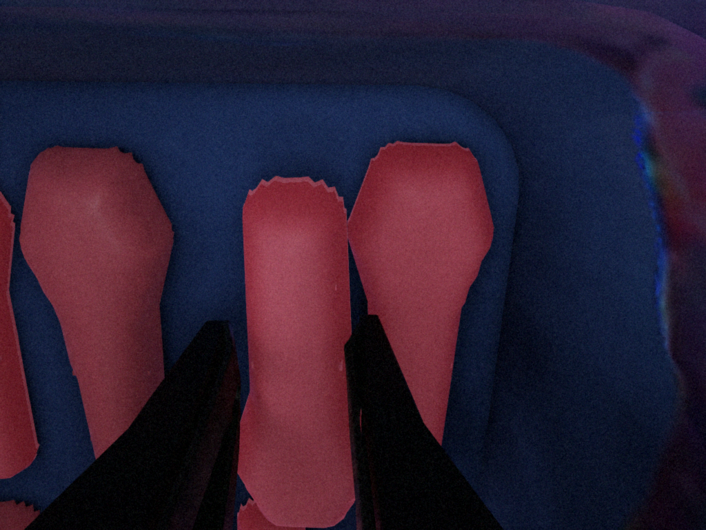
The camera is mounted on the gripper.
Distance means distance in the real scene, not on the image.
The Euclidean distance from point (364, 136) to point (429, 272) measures 29 mm.
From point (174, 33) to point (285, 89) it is 50 mm.
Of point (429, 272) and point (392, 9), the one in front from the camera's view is point (392, 9).
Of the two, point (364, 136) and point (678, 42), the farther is point (364, 136).
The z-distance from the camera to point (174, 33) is 85 mm.
